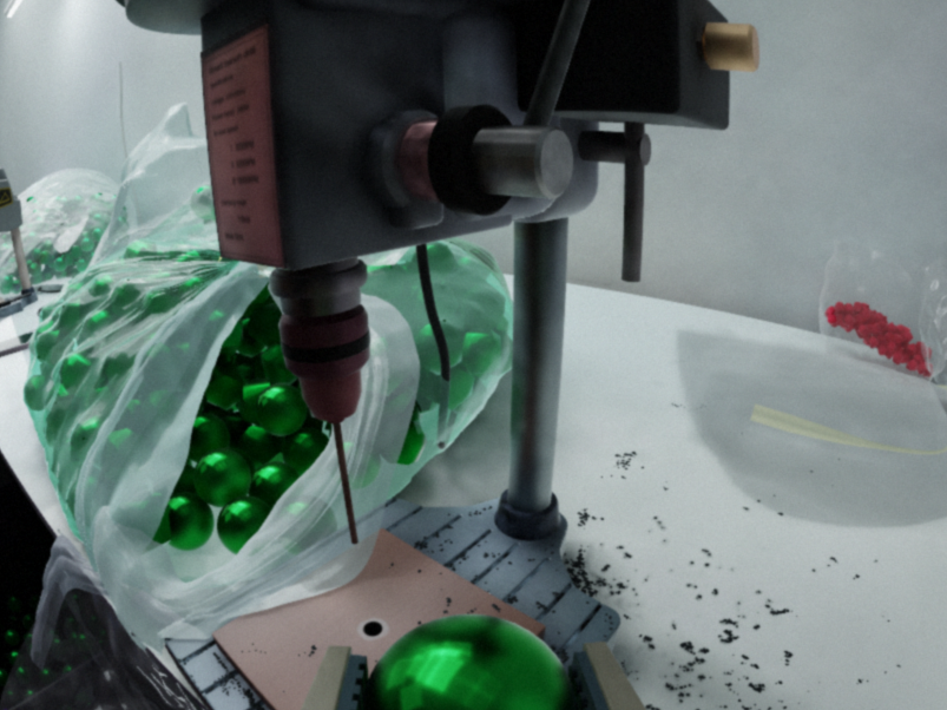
The black bench drill press located at [382, 35] is positioned to the gripper's left.
The up/down move of the end effector in its own frame that lines it up with the black bench drill press located at [382, 35] is fourteen centimetres up.
In the pointing direction, the distance still to close between the jaws and the black bench drill press located at [382, 35] is five centimetres.
